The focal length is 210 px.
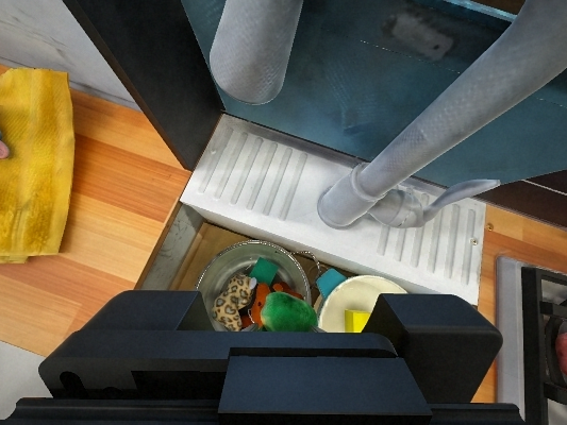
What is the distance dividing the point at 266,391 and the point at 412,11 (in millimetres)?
127

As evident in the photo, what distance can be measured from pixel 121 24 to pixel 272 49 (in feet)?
0.294

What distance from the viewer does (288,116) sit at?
168 millimetres

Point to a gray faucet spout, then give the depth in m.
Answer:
(497, 84), 0.067 m

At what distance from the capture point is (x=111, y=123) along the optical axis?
0.237m

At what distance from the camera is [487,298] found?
0.220 meters

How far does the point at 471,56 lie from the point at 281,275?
0.278 m

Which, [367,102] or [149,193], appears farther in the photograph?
[149,193]

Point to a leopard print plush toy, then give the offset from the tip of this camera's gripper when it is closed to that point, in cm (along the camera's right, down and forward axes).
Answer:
(243, 293), offset (-4.8, 1.7, 10.7)

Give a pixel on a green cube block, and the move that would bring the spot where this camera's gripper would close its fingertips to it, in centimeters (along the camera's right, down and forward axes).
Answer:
[265, 275], offset (-2.2, 0.1, 12.5)

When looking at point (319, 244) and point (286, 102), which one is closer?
point (286, 102)

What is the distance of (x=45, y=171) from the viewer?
0.199 m

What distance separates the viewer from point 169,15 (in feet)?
0.439

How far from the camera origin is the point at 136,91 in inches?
5.14

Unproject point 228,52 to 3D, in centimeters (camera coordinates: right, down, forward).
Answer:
(-2.3, -6.6, 8.7)

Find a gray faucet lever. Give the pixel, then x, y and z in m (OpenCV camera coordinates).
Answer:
(401, 210), at (0.094, -0.001, 0.170)

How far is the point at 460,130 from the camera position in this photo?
0.276ft

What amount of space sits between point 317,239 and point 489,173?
145 millimetres

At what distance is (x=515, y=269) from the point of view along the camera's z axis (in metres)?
0.214

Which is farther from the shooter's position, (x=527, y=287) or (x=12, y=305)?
(x=527, y=287)

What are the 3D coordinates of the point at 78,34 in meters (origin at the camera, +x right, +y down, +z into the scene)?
(-0.163, -0.141, 0.165)
